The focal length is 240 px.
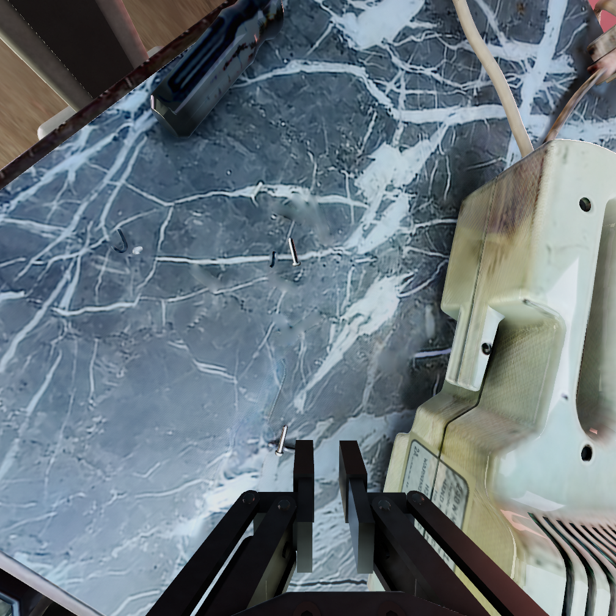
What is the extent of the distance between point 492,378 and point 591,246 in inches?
2.65

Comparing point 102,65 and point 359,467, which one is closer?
point 359,467

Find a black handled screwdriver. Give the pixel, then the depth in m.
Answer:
[206, 83], 0.108 m

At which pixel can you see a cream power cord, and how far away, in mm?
(514, 126), 137 mm

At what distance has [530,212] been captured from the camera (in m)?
0.102

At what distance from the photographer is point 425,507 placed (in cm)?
6.5

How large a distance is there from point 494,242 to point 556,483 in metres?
0.101

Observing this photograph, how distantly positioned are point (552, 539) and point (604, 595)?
13 millimetres

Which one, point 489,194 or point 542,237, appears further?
point 489,194

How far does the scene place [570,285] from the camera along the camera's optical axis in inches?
3.75

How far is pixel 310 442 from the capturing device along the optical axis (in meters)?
0.092

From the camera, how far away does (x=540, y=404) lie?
9.1 centimetres

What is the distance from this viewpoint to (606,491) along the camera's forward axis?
9.5 cm

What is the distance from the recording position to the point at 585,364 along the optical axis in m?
0.119

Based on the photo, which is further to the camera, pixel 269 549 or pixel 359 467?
pixel 359 467

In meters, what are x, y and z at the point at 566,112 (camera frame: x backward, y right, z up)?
(-0.158, 0.171, 0.129)

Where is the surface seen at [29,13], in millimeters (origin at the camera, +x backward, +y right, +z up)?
(-298, -349, 368)

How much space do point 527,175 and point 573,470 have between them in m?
0.124

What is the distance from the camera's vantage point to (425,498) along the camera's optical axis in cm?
6.7
